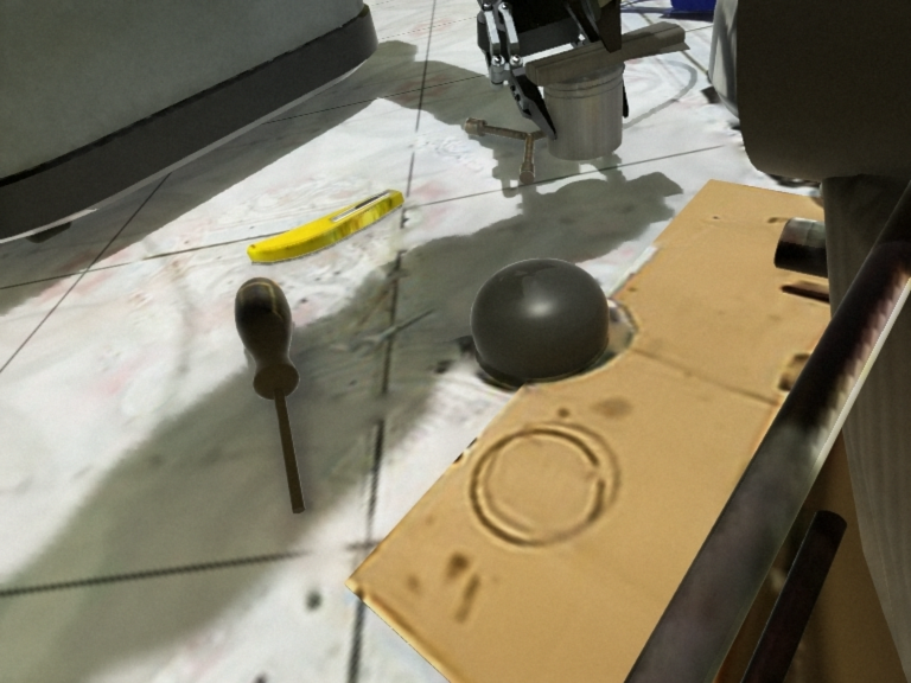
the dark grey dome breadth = 76 mm
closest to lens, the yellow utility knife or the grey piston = The grey piston
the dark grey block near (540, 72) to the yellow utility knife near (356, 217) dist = 184 mm
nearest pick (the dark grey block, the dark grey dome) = The dark grey dome
